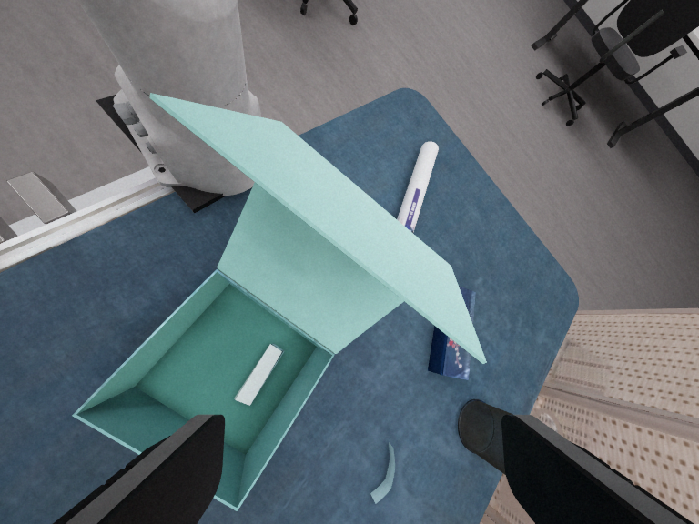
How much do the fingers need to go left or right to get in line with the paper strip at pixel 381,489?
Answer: right by 0.042 m
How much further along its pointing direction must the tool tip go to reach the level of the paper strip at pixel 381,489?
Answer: 0.273 m
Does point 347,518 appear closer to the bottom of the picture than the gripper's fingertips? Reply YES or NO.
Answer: YES
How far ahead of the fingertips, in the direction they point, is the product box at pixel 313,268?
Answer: 0.129 m
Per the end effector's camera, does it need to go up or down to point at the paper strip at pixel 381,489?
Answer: down
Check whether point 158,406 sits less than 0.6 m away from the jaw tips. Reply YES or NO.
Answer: YES
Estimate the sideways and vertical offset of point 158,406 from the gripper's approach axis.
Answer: left by 0.228 m, down by 0.091 m
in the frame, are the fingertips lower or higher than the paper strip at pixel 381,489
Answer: higher
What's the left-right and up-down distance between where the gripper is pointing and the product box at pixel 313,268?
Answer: left by 0.038 m, up by 0.065 m
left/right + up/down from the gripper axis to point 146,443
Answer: left by 0.190 m, down by 0.094 m
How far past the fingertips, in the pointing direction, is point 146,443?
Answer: 0.141 m
